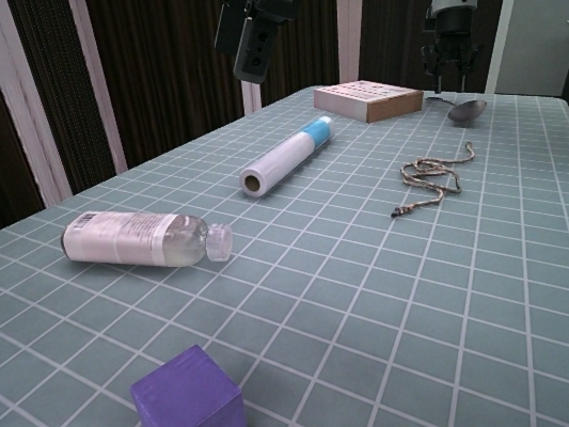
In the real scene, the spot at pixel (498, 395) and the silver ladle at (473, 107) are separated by 67cm, point to point.
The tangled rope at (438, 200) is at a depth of 53cm.
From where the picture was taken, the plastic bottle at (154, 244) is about 40cm away.
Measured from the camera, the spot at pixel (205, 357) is 25cm away.
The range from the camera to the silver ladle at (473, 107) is 80cm.
